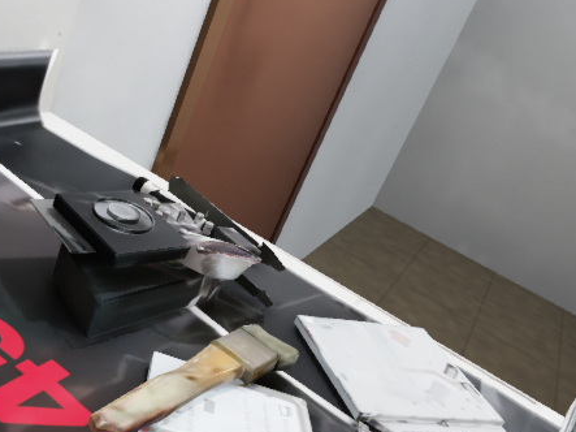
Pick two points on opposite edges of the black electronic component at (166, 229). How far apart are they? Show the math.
True size ≈ 16.7 cm
Endpoints: (58, 193), (285, 269)
Size in pixels = √((285 − 58)² + (269 − 193)²) = 239 px
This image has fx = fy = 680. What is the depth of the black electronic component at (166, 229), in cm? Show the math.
Depth = focal length × true size ÷ size in pixels = 680 × 16.7 ÷ 239 = 47.5 cm
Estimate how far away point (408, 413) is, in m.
0.451
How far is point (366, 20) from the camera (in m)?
1.591
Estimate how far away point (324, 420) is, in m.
0.427
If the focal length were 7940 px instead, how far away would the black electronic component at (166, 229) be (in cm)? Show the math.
Depth = focal length × true size ÷ size in pixels = 7940 × 16.7 ÷ 239 = 554.8 cm
